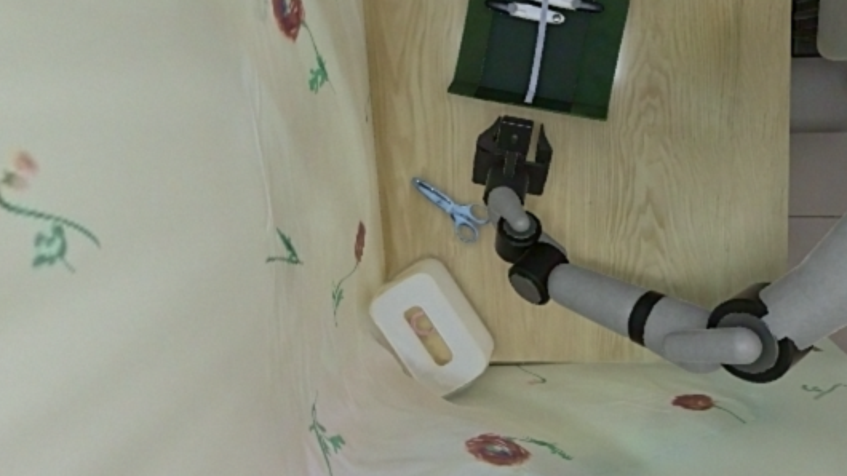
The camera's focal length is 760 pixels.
longest side of the tissue box at pixel (448, 307) - 19 centimeters.
width across the tissue box at pixel (448, 307) - 14 centimeters.
sensor-to-tissue box at pixel (448, 307) distance - 111 centimeters.
measured depth of the dark green cover at pixel (502, 51) - 111 centimeters.
real distance the dark green cover at pixel (502, 51) to the tissue box at pixel (448, 307) - 38 centimeters.
